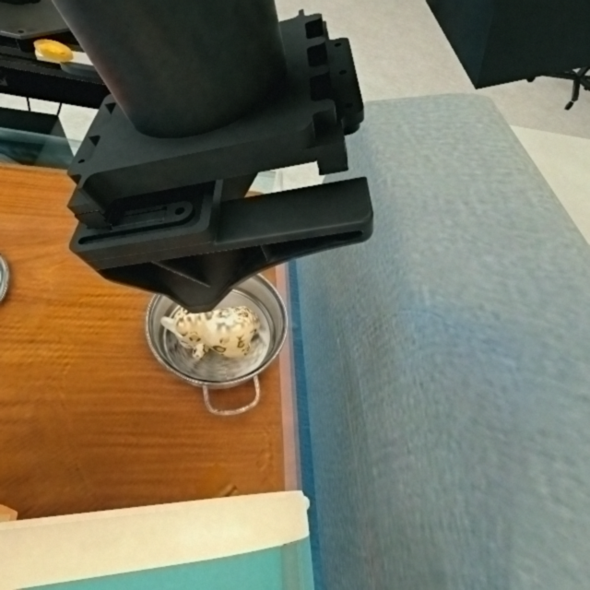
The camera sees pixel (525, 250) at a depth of 24 centimeters.
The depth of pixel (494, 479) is 18 centimeters.
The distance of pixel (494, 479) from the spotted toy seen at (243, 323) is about 17 centimeters.
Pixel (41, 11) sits 33 centimeters from the camera.
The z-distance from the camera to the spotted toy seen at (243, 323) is 24 centimeters.
